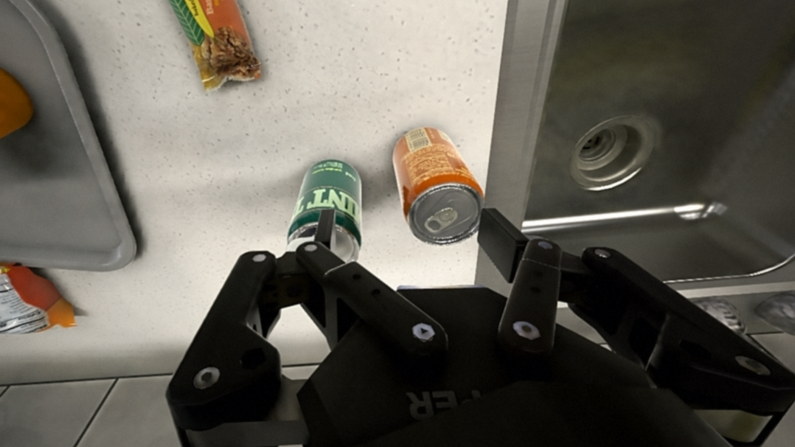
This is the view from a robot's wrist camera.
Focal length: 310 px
<question>Test: the orange soda can @ (448, 183) width greater than 100 millimetres?</question>
<answer>No.</answer>
<question>Say the depth of the wrapped snack bar @ (210, 40). Give it in millimetres. Say it as you would aloud.</question>
<answer>Two hundred twenty-one millimetres.</answer>
